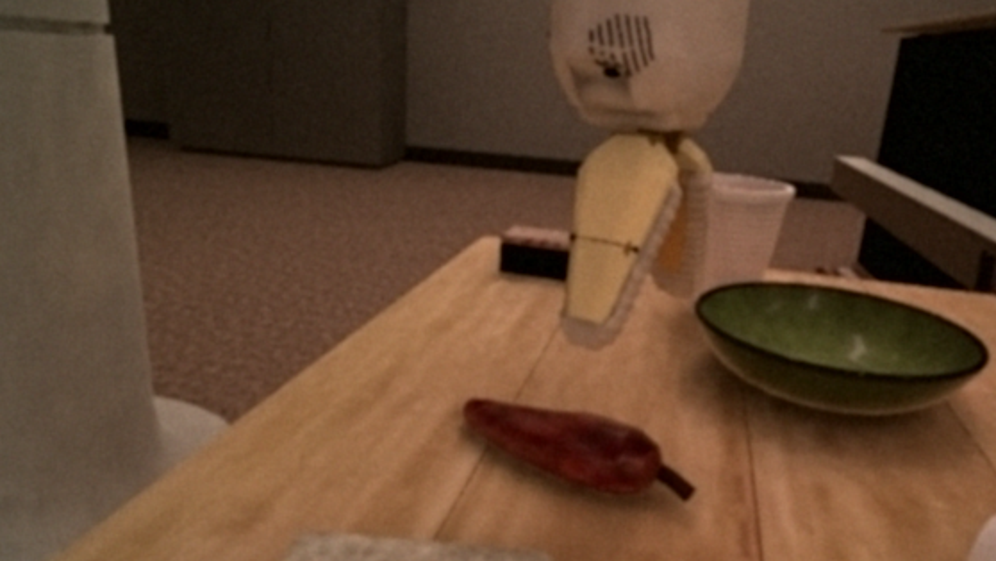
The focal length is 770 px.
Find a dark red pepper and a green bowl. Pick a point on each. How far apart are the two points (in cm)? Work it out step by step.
Dark red pepper: at (529, 431), depth ≈ 42.4 cm
Green bowl: at (805, 322), depth ≈ 65.4 cm
Gap in the image plane ≈ 23.1 cm
Depth gap = 65.4 − 42.4 = 23.0 cm
Distance = √(gap in the image plane² + depth gap²) = √(23.1² + 23.0²) = 32.6 cm
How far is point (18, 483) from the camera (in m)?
0.595
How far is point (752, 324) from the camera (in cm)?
64.1
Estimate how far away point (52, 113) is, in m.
0.547
